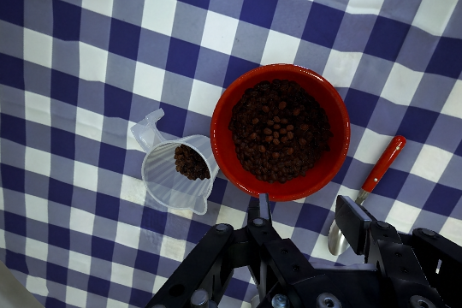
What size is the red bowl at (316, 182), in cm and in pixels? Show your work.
True size ≈ 16.2 cm
Edges: (231, 182), (330, 83)
Size in pixels = √((330 − 231)² + (182 − 83)²) = 140 px
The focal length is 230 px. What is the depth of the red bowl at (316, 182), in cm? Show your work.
Depth = focal length × true size ÷ size in pixels = 230 × 16.2 ÷ 140 = 26.6 cm
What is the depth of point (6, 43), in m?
0.320
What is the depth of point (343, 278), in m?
0.083
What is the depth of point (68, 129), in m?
0.347
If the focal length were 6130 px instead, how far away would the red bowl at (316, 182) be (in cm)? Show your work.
Depth = focal length × true size ÷ size in pixels = 6130 × 16.2 ÷ 140 = 709.3 cm
